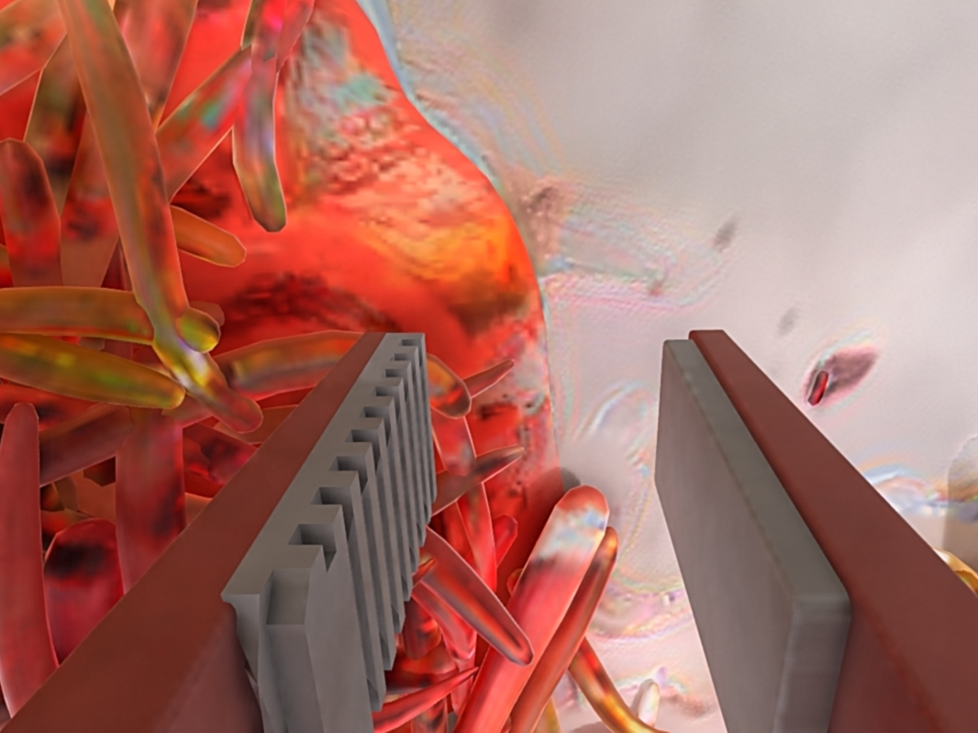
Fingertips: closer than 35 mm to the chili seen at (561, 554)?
No.
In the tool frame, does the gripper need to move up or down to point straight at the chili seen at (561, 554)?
Down.
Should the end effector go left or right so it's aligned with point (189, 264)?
Left.
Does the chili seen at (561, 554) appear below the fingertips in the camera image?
Yes.
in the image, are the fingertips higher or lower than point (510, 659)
Higher.
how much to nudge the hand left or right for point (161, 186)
Left 55 mm.
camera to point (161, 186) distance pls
97 mm.
